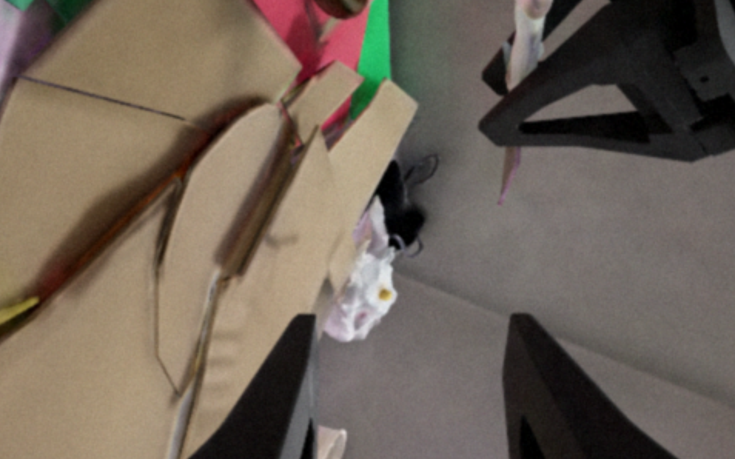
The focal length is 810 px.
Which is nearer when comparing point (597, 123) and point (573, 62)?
point (573, 62)

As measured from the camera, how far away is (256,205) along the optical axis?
46.7 centimetres

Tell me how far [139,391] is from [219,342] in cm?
6.1

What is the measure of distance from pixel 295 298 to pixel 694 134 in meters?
0.319

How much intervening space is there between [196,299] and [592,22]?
258mm

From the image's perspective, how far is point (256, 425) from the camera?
8.8 cm

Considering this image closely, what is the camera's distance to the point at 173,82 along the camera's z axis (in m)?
0.333

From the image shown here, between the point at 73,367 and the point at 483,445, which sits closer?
the point at 73,367

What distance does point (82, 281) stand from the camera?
324mm

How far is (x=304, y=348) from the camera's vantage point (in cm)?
10.7

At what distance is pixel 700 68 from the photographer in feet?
0.743

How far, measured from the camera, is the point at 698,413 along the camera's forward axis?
2.597 ft

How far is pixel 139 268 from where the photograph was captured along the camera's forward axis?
0.366 m

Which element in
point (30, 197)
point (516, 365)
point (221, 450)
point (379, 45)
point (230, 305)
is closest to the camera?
point (221, 450)

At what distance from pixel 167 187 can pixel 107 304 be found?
0.057m

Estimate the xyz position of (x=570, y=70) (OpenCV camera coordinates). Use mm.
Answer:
(66, -52, 263)

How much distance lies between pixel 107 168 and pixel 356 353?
52.1 cm

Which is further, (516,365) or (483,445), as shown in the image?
(483,445)

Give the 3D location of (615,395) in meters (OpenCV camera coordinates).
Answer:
(0.244, 0.163, 0.798)

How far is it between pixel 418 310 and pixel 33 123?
600mm

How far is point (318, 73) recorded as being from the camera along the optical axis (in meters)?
0.453

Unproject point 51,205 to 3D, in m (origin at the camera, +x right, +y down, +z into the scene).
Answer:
(-0.116, -0.009, 0.300)

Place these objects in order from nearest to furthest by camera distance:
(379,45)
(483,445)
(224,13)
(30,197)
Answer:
(30,197) → (224,13) → (379,45) → (483,445)
